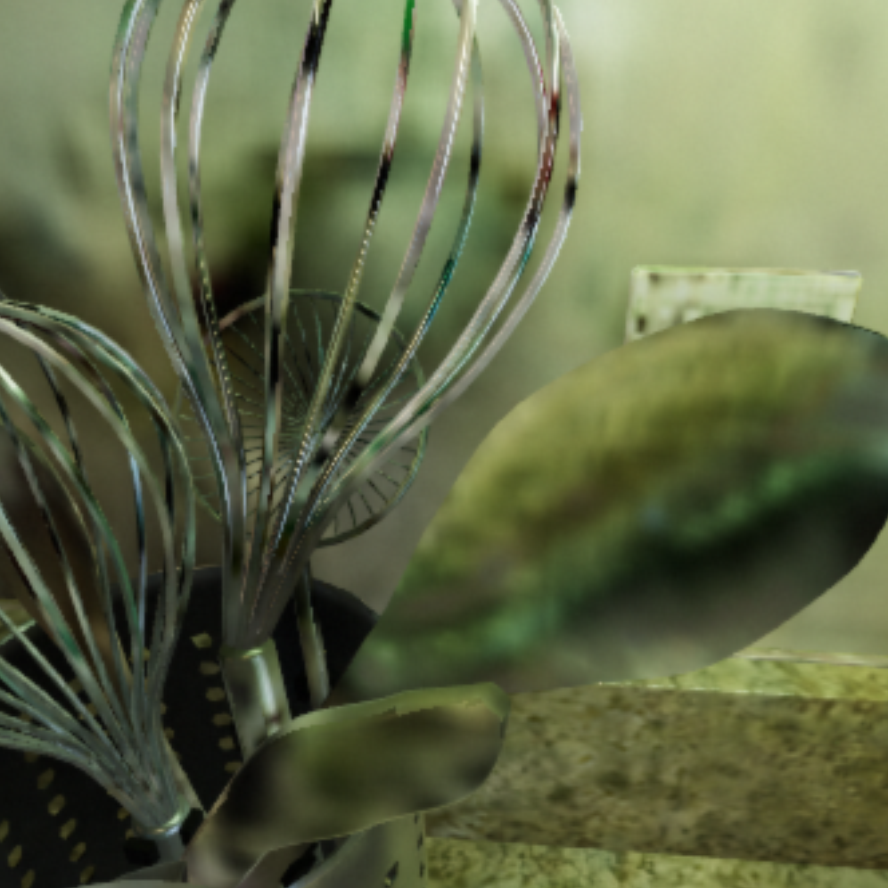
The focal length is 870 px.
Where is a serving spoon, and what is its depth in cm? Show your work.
Pixel: (683, 485)
Edge pixels: (558, 377), (657, 676)
Apparent span = √((657 − 558)² + (676 − 377)²) = 315 px
True span ≈ 5.4 cm
Distance = focal length × true span ÷ apparent span = 870 × 5.4 ÷ 315 = 14.9 cm
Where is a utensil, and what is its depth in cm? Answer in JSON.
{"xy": [271, 798], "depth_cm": 16.2}
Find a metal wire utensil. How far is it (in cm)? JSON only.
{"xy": [263, 597], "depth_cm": 21.3}
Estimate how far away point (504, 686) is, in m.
0.161
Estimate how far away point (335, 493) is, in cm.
20.3
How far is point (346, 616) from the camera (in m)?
0.252
